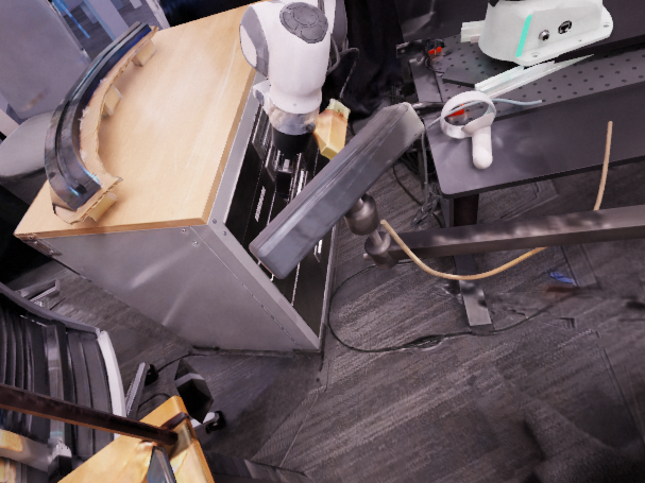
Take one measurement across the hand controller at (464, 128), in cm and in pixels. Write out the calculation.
True span ≈ 8.7 cm
Edges: (441, 126), (490, 131)
Span in the image = √((490 - 441)² + (131 - 126)²) = 49 px
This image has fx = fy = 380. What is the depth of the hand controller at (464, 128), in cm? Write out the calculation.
Depth = focal length × true span / span in the image = 380 × 8.7 / 49 = 67.5 cm
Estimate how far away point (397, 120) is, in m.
0.298
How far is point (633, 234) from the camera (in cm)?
30.3
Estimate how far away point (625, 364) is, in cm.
109.3
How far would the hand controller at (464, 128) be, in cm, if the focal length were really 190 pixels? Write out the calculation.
Depth = focal length × true span / span in the image = 190 × 8.7 / 49 = 33.7 cm
